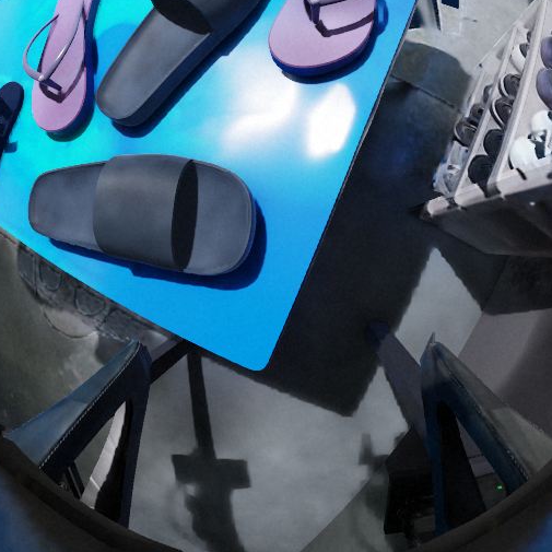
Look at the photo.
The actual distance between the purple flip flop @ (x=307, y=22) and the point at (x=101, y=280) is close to 32.6 cm.
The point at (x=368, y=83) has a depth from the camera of 26.5 cm.
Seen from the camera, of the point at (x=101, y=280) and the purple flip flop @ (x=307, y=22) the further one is the point at (x=101, y=280).
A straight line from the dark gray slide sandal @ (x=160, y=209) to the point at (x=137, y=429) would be 18.7 cm long.
